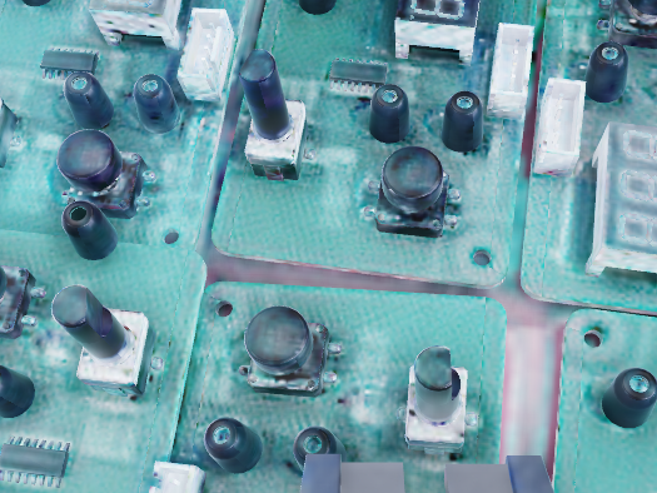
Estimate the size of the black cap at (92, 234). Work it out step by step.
Actual size ≈ 1.1 cm
Endpoints: (73, 201), (105, 257)
Apparent size = √((105 − 73)² + (257 − 201)²) = 64 px
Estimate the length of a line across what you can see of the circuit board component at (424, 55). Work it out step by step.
Actual size ≈ 5.1 cm
Endpoints: (257, 37), (530, 67)
Apparent size = √((530 − 257)² + (67 − 37)²) = 275 px
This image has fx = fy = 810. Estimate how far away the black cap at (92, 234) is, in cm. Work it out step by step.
Distance from the camera = focal length × actual size ÷ apparent size = 810 × 1.1 ÷ 64 = 13.9 cm
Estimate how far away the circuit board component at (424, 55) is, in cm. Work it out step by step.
Distance from the camera = focal length × actual size ÷ apparent size = 810 × 5.1 ÷ 275 = 15.0 cm
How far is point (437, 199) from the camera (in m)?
0.14
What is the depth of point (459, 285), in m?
0.14
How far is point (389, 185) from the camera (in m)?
0.13
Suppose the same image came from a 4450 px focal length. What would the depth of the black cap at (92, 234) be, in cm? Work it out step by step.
Distance from the camera = focal length × actual size ÷ apparent size = 4450 × 1.1 ÷ 64 = 76.5 cm
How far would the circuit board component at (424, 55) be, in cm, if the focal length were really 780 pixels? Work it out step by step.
Distance from the camera = focal length × actual size ÷ apparent size = 780 × 5.1 ÷ 275 = 14.5 cm
